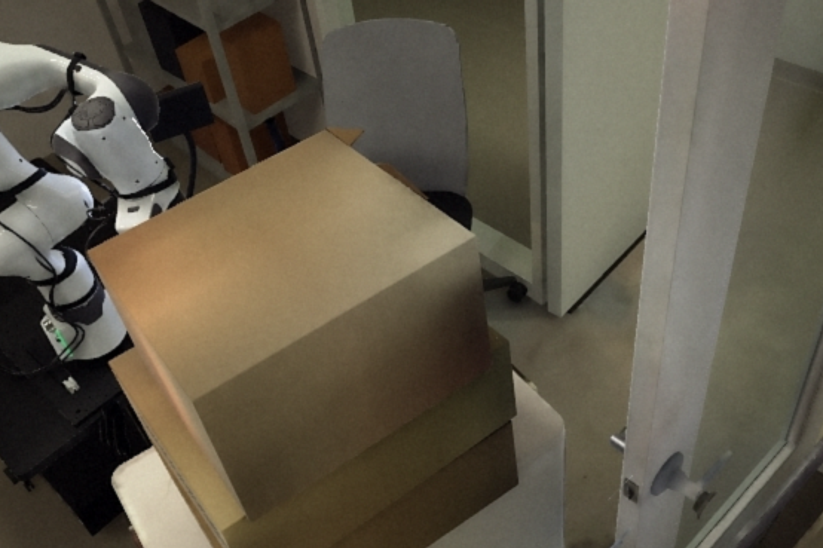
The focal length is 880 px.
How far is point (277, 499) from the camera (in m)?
0.72
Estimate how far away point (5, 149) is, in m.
1.65
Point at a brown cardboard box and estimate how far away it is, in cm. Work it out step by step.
Position in the image: (366, 317)
Edge pixels: (162, 391), (441, 210)
Span in pixels = √((441 − 162)² + (391 − 210)²) = 333 px
Actual span ≈ 27.6 cm
Depth = focal length × actual span / span in pixels = 880 × 27.6 / 333 = 72.9 cm
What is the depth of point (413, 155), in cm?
289.3
